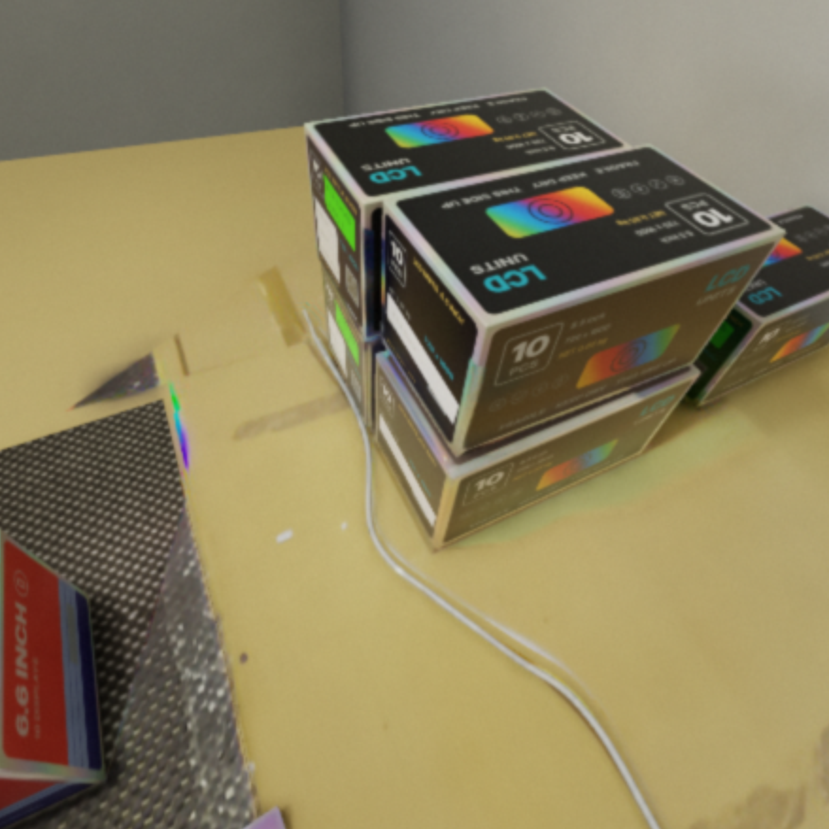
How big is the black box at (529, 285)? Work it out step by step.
Actual span ≈ 19.9 cm
Edge pixels: (383, 343), (739, 202)
Span in the image = √((739 − 383)² + (343 − 202)²) = 383 px
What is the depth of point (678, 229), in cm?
24.7
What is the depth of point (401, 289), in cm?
26.6
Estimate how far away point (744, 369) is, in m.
0.410
